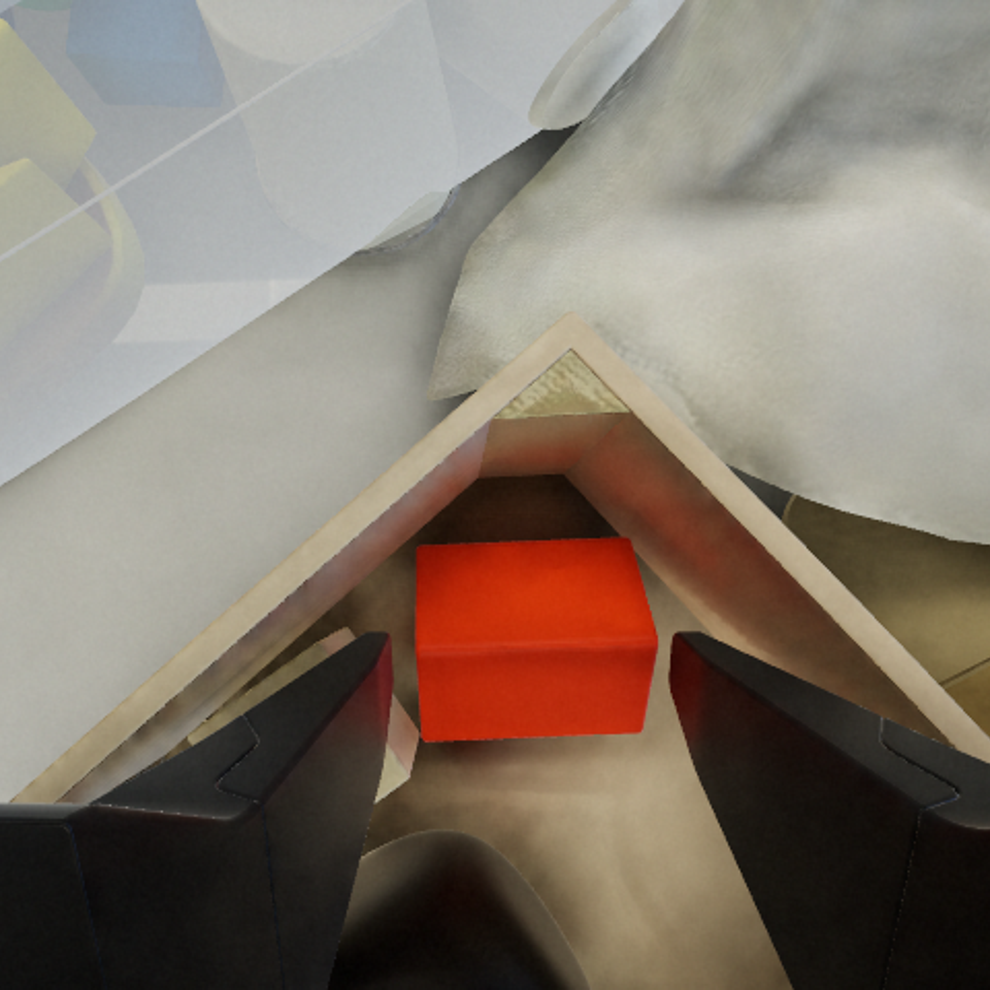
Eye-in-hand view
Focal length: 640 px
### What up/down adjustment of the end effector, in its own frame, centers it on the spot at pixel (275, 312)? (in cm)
up by 5.7 centimeters

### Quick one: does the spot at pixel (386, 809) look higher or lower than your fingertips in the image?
lower

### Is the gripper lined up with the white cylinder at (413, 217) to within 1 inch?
no

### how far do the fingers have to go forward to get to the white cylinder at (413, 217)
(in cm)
roughly 6.4 centimeters

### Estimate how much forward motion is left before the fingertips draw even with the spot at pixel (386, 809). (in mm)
roughly 17 millimeters

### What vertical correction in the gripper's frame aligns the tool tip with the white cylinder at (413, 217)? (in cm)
up by 7.8 centimeters

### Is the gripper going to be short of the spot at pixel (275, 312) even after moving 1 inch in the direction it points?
yes

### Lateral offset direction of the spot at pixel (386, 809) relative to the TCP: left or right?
left

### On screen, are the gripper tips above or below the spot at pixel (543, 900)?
above

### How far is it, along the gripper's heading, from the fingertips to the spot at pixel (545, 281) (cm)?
roughly 3.4 centimeters

